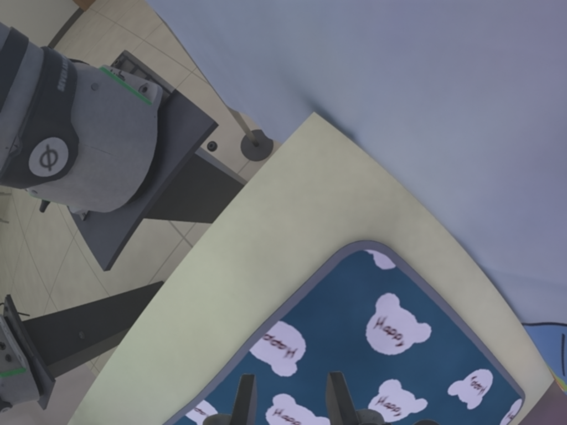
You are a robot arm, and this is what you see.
the depth at pixel (343, 359), in cm?
20.8
Checking: how far is pixel (194, 346) from my camera right now, in cm?
23.2
Tell me the distance between pixel (91, 280) and pixel (84, 188). Measure in cm.
136.6
